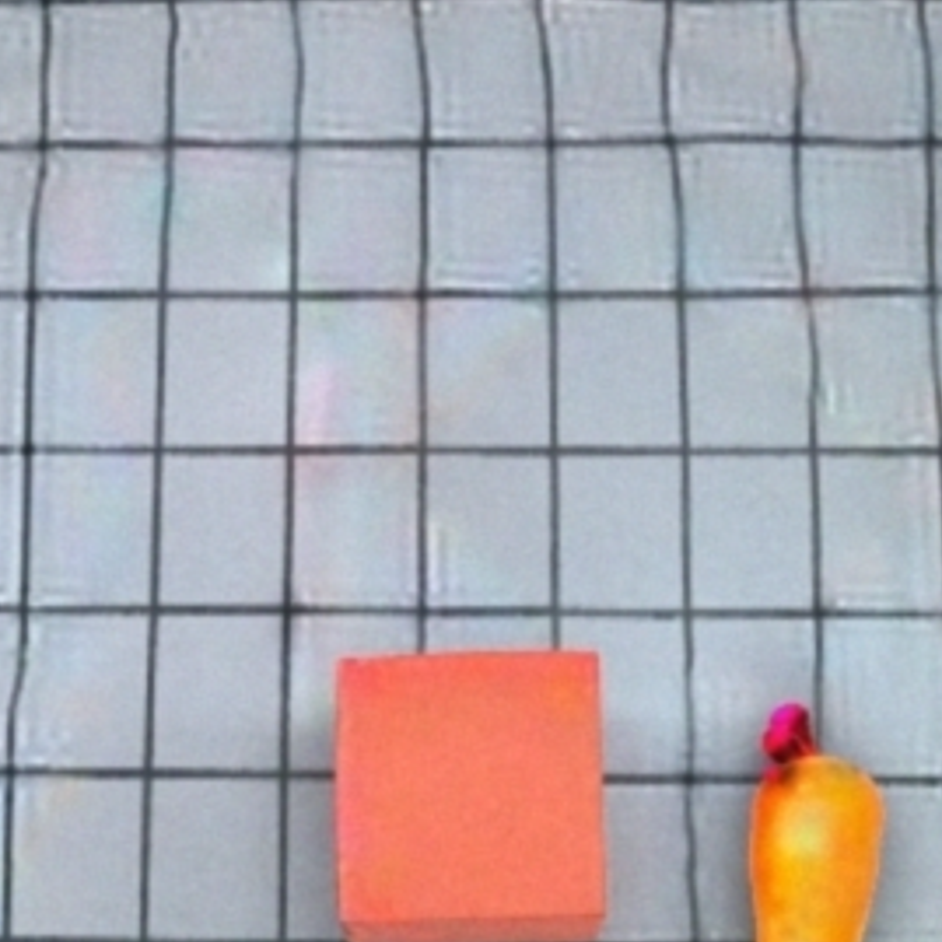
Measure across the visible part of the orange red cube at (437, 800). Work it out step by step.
Actual size: about 6.9 cm
Endpoints: (337, 800), (602, 800)
Size in the image = 602 - 337 = 265 px
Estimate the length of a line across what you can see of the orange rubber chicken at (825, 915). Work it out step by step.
Actual size: about 3.0 cm
Endpoints: (757, 915), (868, 915)
Size in the image = 868 - 757 = 111 px
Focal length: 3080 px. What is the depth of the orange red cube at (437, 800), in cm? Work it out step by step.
Distance from the camera = focal length * actual size / size in the image = 3080 * 6.9 / 265 = 80.2 cm
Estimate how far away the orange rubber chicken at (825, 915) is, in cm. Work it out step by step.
Distance from the camera = focal length * actual size / size in the image = 3080 * 3.0 / 111 = 83.2 cm
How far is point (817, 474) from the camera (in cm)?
89.1
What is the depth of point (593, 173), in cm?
91.8
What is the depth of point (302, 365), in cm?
90.7
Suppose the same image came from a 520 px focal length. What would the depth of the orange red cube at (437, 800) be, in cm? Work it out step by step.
Distance from the camera = focal length * actual size / size in the image = 520 * 6.9 / 265 = 13.5 cm
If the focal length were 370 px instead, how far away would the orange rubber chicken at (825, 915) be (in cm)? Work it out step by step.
Distance from the camera = focal length * actual size / size in the image = 370 * 3.0 / 111 = 10.0 cm
